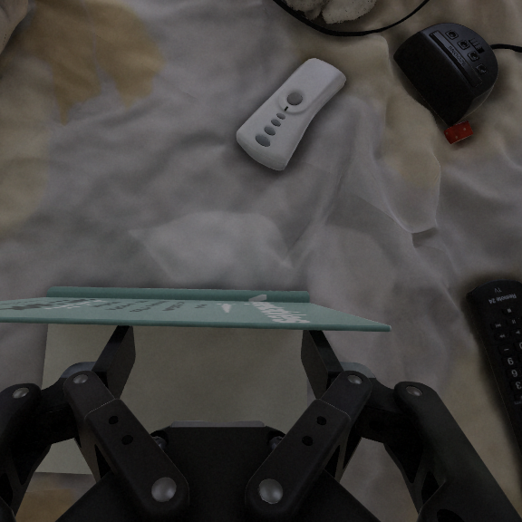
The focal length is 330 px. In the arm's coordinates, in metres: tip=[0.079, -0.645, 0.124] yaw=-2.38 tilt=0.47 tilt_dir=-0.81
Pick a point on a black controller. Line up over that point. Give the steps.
Black controller: at (458, 74)
Going straight down, the gripper lands at: (219, 314)
Offset right in the image ≈ 0.229 m
Offset up in the image ≈ 0.228 m
Image right, in the arm's axes = (cos(yaw), sin(yaw)) = (cos(-2.38), sin(-2.38)) = (-0.724, -0.690)
Image up, in the arm's axes = (-sin(yaw), cos(yaw)) = (0.690, -0.724)
Move = offset right × image right + offset up × image up = 0.229 × (-0.724, -0.690) + 0.228 × (0.690, -0.724) = (-0.008, -0.323) m
Target = tip + move = (0.079, -0.645) + (-0.008, -0.323) = (0.071, -0.968) m
Distance to move = √((-0.008)² + (-0.323)²) = 0.323 m
Lined up to begin with (within 0.02 m)? 0.323 ≥ 0.02, so no
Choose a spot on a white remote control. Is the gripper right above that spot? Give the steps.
White remote control: at (282, 122)
Going straight down, the gripper lands at: (219, 314)
Offset right in the image ≈ 0.061 m
Offset up in the image ≈ 0.186 m
Image right, in the arm's axes = (cos(yaw), sin(yaw)) = (cos(-2.38), sin(-2.38)) = (-0.724, -0.690)
Image up, in the arm's axes = (-sin(yaw), cos(yaw)) = (0.690, -0.724)
Move = offset right × image right + offset up × image up = 0.061 × (-0.724, -0.690) + 0.186 × (0.690, -0.724) = (0.084, -0.177) m
Target = tip + move = (0.079, -0.645) + (0.084, -0.177) = (0.163, -0.822) m
Distance to move = √(0.084² + (-0.177)²) = 0.196 m
Lined up (within 0.02 m)? 0.196 ≥ 0.02, so no
